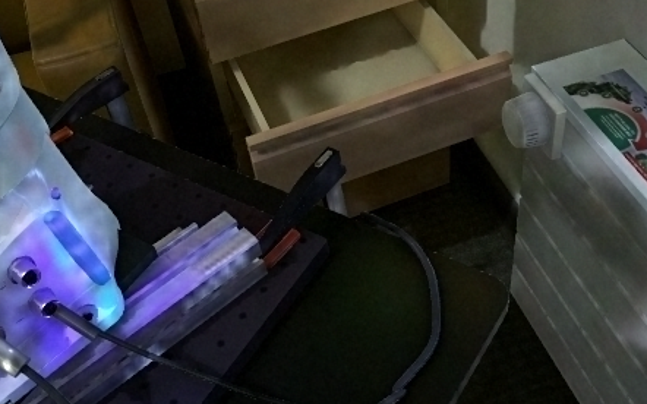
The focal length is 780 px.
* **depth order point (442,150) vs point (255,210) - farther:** Point (442,150)
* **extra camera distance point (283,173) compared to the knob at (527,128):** 19 centimeters
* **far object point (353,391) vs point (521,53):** Point (521,53)
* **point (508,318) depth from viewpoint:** 141 centimeters
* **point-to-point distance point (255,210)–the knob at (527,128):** 41 centimeters
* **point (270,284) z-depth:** 56 centimeters
